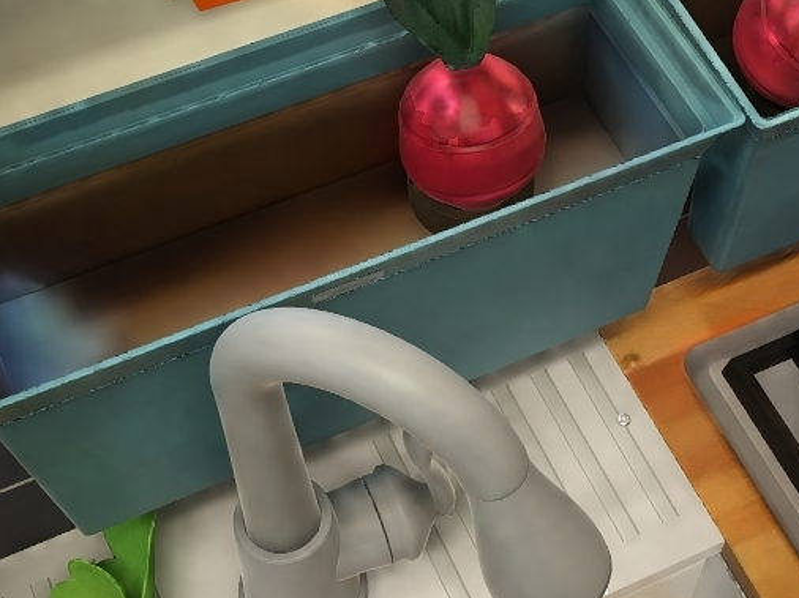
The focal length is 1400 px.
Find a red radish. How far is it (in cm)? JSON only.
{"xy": [472, 119], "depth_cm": 45.8}
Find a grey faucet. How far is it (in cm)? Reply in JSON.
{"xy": [517, 515], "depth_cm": 37.8}
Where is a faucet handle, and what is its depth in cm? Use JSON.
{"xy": [406, 507], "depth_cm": 50.2}
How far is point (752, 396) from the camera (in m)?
0.566
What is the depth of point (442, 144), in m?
0.462
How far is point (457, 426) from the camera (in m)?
0.354
